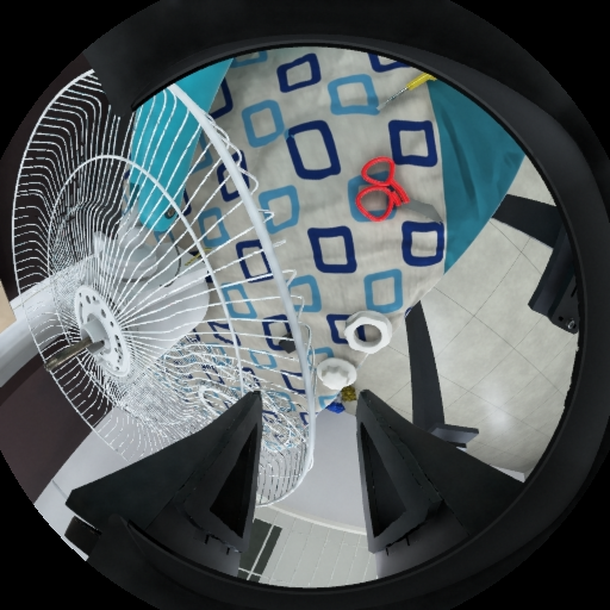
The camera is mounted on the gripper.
(1) how far left-right is point (231, 188) relative to the hand
A. 0.08 m to the left B. 0.08 m to the right
Solution: A
(2) What's the forward offset of the white blade cap located at (330, 367) from the fingertips along the tool axis?
A. 0.09 m B. 0.34 m C. 0.18 m
Solution: C
(3) Which way to the white blade cap located at (330, 367) from the tool tip, left or right?
A. right B. left
Solution: A
